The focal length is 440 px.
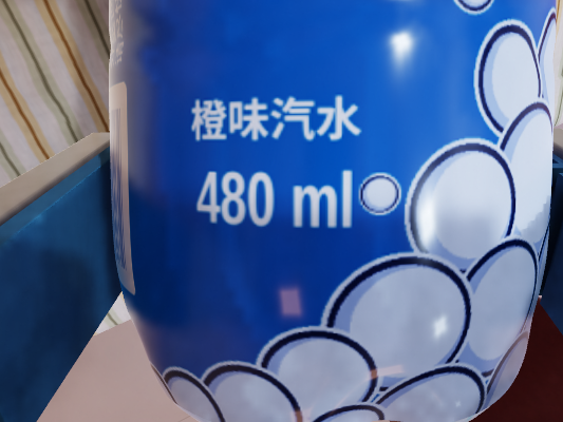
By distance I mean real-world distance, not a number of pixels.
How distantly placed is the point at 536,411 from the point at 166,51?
0.321m

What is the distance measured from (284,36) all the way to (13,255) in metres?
0.037

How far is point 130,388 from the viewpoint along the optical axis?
3.767ft

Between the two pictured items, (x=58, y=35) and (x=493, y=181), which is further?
(x=58, y=35)

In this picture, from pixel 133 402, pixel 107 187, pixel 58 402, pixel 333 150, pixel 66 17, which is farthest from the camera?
pixel 133 402

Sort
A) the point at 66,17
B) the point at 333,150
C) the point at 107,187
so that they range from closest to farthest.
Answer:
1. the point at 333,150
2. the point at 107,187
3. the point at 66,17

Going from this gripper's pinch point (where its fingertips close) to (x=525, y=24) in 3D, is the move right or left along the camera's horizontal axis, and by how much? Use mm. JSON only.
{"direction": "right", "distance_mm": 18}

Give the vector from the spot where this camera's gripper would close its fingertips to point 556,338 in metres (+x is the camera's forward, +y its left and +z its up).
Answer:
(0.228, -0.193, -0.097)

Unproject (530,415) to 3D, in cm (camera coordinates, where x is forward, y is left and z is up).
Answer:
(27.2, -15.9, -13.0)

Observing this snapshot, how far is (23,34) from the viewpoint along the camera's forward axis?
0.115 metres

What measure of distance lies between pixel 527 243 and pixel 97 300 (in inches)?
2.32

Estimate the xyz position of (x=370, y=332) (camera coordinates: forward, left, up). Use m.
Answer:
(0.043, -0.009, -0.012)

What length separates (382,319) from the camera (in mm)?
43

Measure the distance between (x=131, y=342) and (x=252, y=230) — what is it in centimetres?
115.1

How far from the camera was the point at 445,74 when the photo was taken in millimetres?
41

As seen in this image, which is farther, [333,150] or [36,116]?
[36,116]

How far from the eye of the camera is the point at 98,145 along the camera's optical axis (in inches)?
2.94

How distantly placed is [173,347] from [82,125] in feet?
0.325

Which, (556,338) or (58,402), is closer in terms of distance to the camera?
(556,338)

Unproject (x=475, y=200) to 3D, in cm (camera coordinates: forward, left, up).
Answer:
(4.3, -2.0, 0.1)

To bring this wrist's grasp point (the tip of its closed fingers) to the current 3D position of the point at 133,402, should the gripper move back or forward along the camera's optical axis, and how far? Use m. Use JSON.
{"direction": "forward", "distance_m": 1.089}

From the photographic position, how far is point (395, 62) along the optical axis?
0.040 metres

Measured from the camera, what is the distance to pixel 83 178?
63 mm

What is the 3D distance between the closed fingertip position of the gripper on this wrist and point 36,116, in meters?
0.089

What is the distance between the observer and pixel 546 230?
0.177 feet

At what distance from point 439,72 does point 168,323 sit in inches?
1.56

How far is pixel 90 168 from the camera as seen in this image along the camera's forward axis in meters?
0.067
